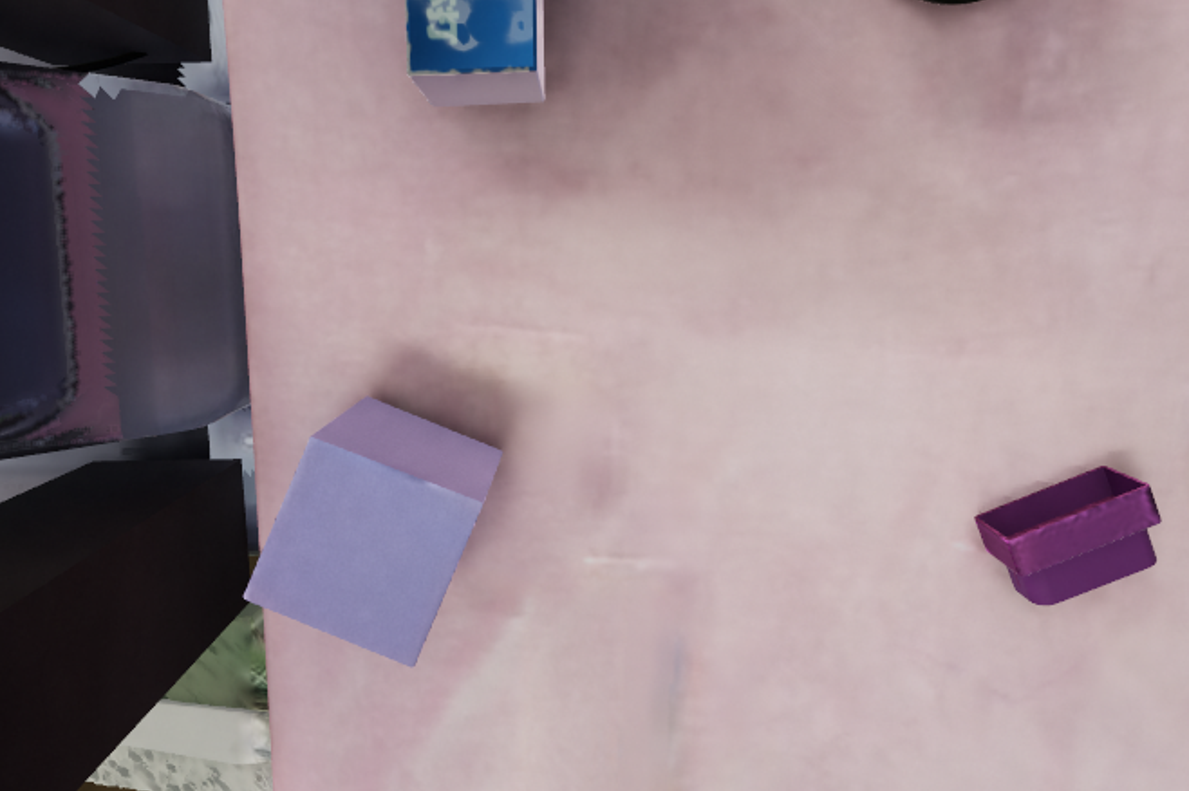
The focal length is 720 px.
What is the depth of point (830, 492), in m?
0.34
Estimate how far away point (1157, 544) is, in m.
0.34
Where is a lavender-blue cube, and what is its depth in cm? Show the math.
Location: (383, 582)
Opposite edges: (328, 633), (418, 417)
Span in the image = √((418 − 328)² + (633 − 417)²) = 234 px
Physical span ≈ 9.4 cm
Depth = focal length × physical span ÷ span in the image = 720 × 9.4 ÷ 234 = 28.9 cm
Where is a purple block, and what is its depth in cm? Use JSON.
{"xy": [1090, 515], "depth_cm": 30.9}
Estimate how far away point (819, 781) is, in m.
0.35
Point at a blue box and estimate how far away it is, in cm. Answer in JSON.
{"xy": [450, 49], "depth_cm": 24.7}
